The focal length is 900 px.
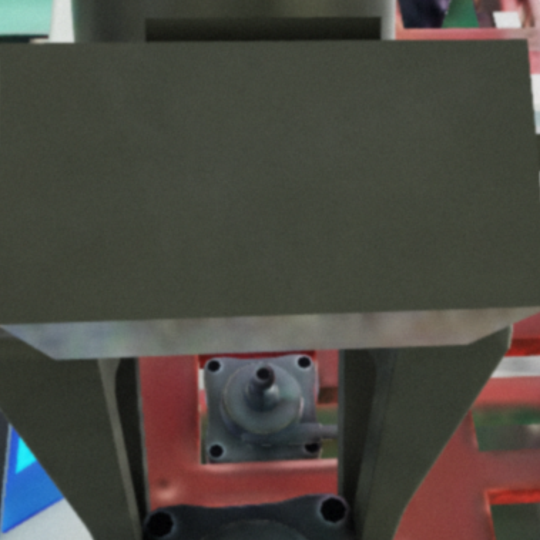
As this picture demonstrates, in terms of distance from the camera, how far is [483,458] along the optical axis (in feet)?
1.055

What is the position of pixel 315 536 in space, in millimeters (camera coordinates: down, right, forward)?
(53, 9, 175)

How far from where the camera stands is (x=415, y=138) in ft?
0.234

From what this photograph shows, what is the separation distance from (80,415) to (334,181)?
88 millimetres

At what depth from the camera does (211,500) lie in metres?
0.310

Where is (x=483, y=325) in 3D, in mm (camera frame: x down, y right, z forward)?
(5, 19, 78)

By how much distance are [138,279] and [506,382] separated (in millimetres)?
366

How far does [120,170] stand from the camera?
6.9cm

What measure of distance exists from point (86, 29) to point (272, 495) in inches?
8.02

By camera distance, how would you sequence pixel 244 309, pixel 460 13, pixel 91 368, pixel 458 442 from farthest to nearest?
pixel 460 13
pixel 458 442
pixel 91 368
pixel 244 309

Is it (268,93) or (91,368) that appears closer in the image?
(268,93)

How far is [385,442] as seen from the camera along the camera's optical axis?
0.157 metres

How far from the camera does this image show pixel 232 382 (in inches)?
12.84

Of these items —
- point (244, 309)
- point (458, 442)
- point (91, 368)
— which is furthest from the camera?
point (458, 442)

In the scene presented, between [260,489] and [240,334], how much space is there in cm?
24.6

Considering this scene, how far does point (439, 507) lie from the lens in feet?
1.020

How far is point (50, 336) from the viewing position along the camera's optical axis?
0.242ft

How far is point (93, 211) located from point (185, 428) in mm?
264

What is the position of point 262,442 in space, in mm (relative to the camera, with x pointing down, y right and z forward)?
(62, -3, 318)

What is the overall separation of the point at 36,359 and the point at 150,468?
18.7 centimetres

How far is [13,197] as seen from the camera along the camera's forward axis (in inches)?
2.69

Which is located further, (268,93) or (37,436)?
(37,436)
